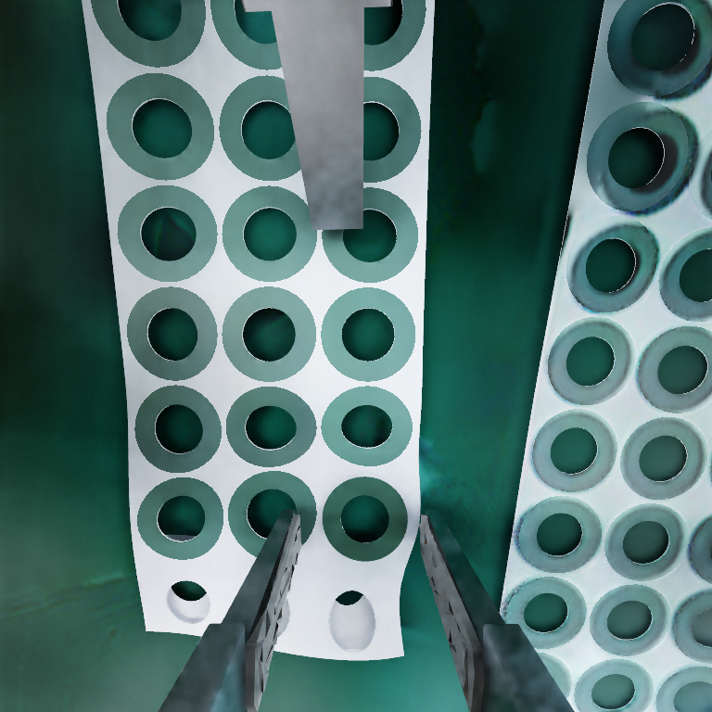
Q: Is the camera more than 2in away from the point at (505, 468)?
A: Yes
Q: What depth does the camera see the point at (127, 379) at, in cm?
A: Its depth is about 8.6cm.
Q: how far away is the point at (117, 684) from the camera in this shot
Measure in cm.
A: It's roughly 10.3cm from the lens.
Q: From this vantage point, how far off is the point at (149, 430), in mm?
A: 87mm from the camera.
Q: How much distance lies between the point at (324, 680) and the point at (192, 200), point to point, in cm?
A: Somewhere around 19.5cm.
